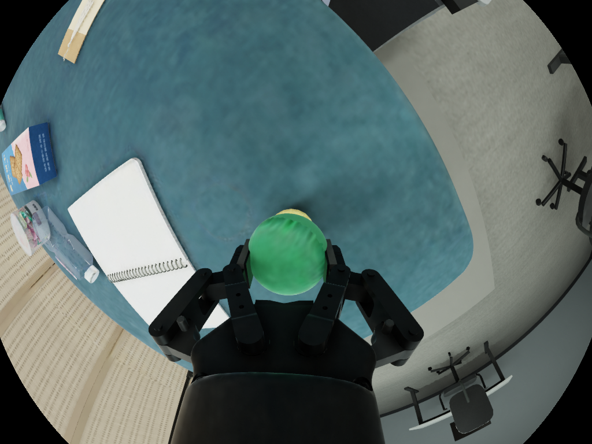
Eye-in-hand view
the clear plastic bottle at [64, 242] vertical offset from gripper line, gripper frame (centimetres) = 4 down
the white spiral notebook at [114, 214] lateral position vs fingertips (centimetres) = 24 left
the clear plastic bottle at [64, 242] L-R distance from jaws (centimetres) = 40 left
the clear plastic bottle at [64, 242] distance from lens (centimetres) = 23
